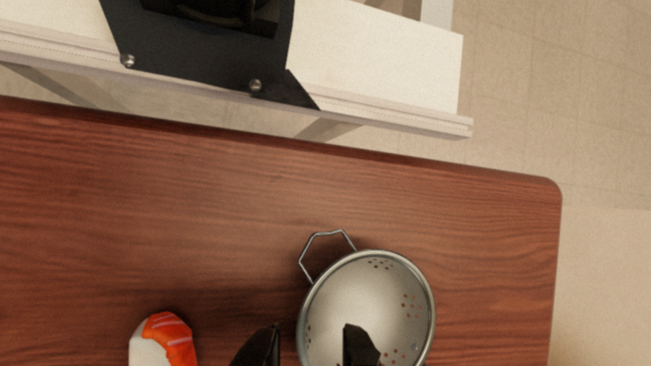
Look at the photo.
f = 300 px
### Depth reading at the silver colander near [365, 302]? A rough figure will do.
Depth: 0.22 m.

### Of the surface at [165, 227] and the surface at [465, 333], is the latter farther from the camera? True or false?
true

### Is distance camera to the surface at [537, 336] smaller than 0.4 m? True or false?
true

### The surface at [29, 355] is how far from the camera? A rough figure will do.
0.16 m.

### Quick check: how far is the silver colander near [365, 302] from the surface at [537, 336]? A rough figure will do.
0.19 m

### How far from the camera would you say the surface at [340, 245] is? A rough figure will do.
It's roughly 0.22 m from the lens.

